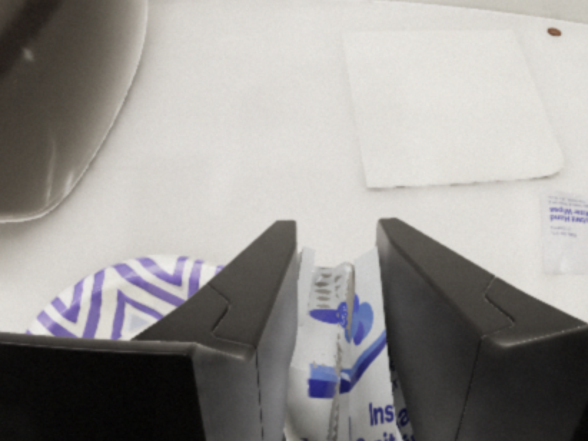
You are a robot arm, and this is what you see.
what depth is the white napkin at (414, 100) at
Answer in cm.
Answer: 32.4
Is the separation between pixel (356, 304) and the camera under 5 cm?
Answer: no
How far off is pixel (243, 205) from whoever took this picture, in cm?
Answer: 29.6
